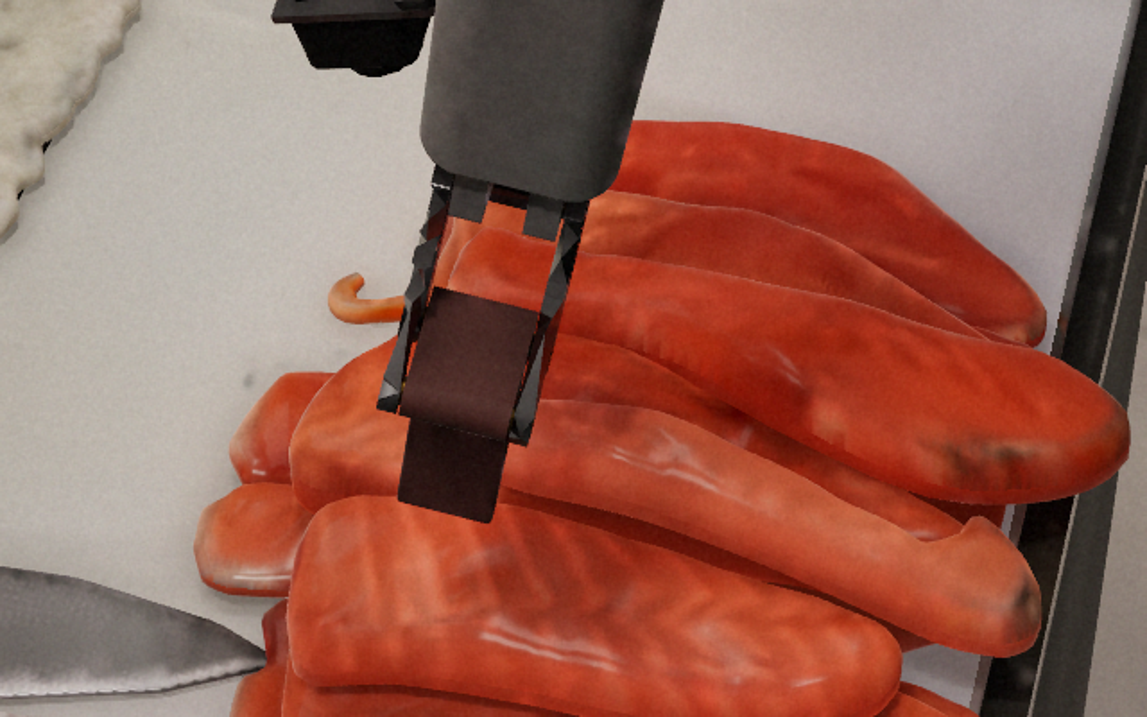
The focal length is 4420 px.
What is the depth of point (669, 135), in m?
1.133
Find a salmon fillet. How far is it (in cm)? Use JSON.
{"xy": [807, 380], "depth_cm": 102.9}
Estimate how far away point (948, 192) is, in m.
1.139
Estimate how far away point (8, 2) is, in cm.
117.2
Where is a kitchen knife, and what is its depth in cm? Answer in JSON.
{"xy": [43, 626], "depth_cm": 105.7}
